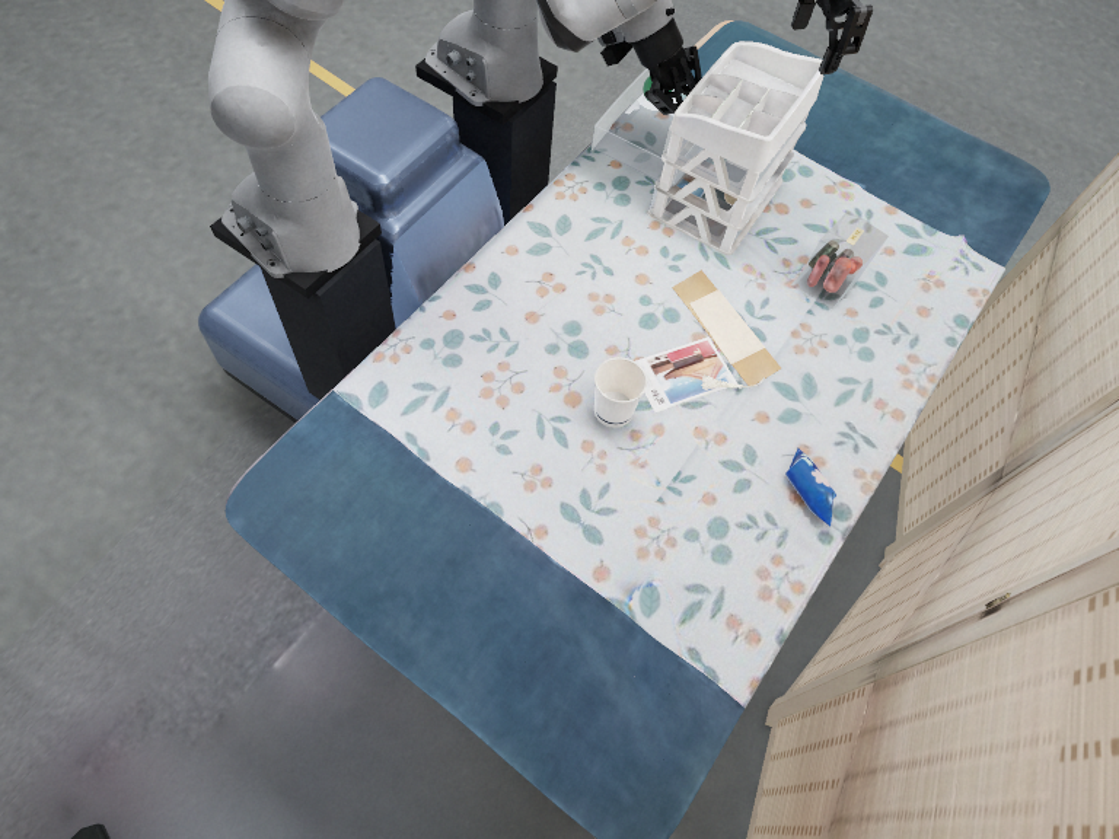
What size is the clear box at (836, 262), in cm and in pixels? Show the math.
Actual size ≈ 14.0 cm
Endpoints: (812, 297), (866, 221)
Size in pixels = √((866 − 812)² + (297 − 221)²) = 93 px
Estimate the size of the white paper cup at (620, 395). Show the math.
Actual size ≈ 10.0 cm
Endpoints: (620, 358), (620, 426)
Size in pixels = 426 − 358 = 68 px
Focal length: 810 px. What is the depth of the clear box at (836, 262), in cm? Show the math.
Depth = focal length × actual size / size in pixels = 810 × 14.0 / 93 = 121.9 cm
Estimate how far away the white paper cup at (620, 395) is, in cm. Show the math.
Depth = focal length × actual size / size in pixels = 810 × 10.0 / 68 = 119.1 cm
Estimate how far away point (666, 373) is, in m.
1.23
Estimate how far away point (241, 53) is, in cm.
92.0
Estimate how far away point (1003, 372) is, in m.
1.61
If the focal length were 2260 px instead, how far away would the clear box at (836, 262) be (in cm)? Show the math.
Depth = focal length × actual size / size in pixels = 2260 × 14.0 / 93 = 340.2 cm
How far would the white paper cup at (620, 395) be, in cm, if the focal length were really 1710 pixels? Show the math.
Depth = focal length × actual size / size in pixels = 1710 × 10.0 / 68 = 251.5 cm
